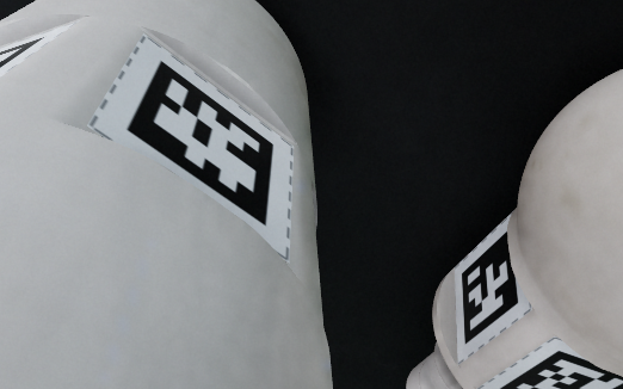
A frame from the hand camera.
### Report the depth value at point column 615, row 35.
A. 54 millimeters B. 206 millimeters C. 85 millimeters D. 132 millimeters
D. 132 millimeters

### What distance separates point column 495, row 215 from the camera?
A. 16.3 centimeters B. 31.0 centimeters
A. 16.3 centimeters

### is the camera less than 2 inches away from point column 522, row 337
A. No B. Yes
A. No

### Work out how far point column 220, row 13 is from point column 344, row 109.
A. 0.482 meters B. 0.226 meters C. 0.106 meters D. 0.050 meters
D. 0.050 meters

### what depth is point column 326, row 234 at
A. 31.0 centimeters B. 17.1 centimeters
B. 17.1 centimeters

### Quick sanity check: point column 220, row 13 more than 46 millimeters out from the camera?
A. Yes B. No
A. Yes

